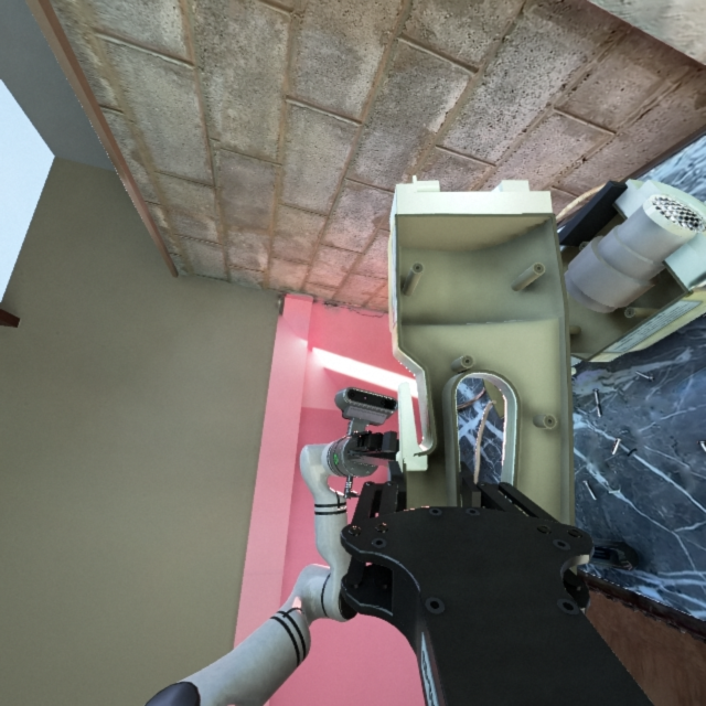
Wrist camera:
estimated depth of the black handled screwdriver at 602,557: 266 millimetres.
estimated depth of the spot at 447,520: 129 millimetres.
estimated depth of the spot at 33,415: 1501 millimetres.
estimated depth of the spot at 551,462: 185 millimetres.
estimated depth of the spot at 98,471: 1526 millimetres.
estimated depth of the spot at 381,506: 143 millimetres.
